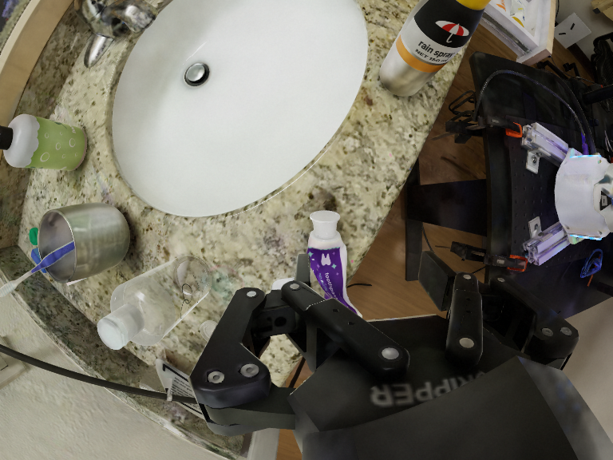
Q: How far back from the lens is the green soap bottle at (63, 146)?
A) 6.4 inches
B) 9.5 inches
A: B
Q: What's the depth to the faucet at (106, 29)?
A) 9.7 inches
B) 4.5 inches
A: A
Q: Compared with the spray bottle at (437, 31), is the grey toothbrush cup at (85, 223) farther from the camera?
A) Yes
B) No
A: A
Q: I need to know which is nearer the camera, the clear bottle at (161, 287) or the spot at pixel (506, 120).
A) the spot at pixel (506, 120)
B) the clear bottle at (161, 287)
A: B
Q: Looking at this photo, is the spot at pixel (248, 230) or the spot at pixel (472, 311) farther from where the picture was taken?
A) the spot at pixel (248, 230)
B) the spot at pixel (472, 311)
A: A
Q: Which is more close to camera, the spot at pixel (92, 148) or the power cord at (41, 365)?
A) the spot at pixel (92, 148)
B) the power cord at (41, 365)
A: B
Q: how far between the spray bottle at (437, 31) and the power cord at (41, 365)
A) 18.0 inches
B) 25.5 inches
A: A
